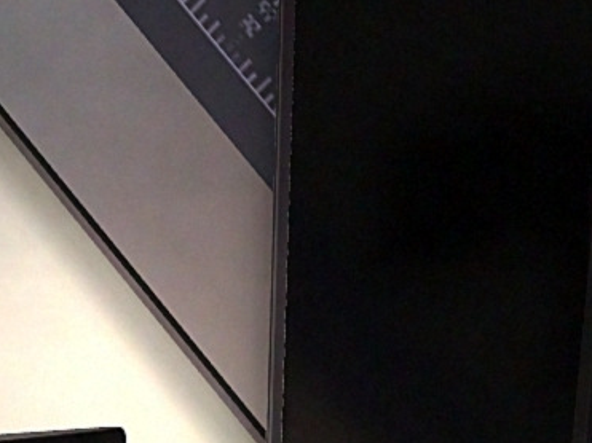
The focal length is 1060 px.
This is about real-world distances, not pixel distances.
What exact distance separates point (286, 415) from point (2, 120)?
109 millimetres

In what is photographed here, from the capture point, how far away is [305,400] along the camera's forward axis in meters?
0.260

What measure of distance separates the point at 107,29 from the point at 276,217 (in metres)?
0.067

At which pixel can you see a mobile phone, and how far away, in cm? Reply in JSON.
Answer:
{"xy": [426, 354], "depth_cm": 24.6}

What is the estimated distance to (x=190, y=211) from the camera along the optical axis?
0.902 ft

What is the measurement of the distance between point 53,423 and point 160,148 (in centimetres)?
8.7

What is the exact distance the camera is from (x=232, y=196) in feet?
0.885

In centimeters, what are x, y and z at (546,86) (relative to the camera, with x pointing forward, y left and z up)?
(22.3, -5.3, 2.9)

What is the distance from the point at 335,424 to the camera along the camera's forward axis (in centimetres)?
25.8

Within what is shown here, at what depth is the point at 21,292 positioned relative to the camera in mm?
300

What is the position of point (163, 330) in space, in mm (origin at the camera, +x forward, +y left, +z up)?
(285, 34, -29)

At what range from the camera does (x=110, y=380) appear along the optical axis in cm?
29.5

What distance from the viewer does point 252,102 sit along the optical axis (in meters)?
0.262

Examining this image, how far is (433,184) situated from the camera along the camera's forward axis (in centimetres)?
23.7

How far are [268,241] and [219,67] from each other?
0.045 m
